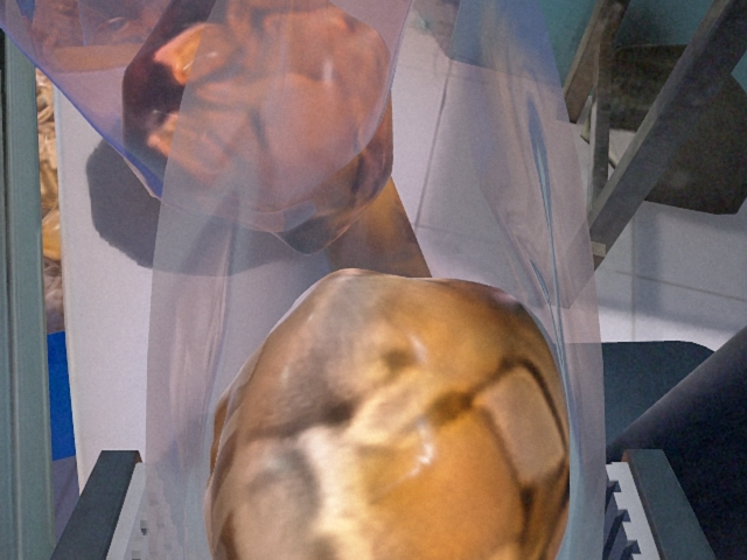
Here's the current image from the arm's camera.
Query: Is the closest approach of the TCP's axis to point (525, 526) within 3.6 cm?
Result: no
Query: Fingertips: closer than 48 cm to point (14, 147)?
Result: yes
Query: How far away from the fingertips is point (19, 398)? Tell me briefly.
Result: Estimated at 22.8 cm.
Query: Forward distance along the tool axis, fingertips to point (525, 526)? Tell me briefly.
Result: That'd be 4.7 cm.
